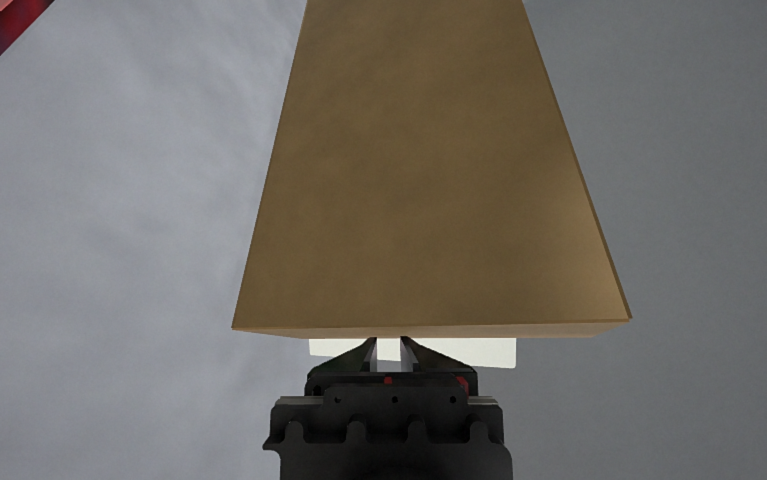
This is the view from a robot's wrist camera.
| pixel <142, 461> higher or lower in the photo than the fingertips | lower |
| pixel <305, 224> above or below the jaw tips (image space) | above |
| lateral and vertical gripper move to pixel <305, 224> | left: 6.6 cm and up: 9.4 cm |
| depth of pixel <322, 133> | 25.5 cm |
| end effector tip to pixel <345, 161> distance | 15.2 cm |
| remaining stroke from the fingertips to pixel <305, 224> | 1.8 cm |
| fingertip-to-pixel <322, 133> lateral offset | left: 6.0 cm |
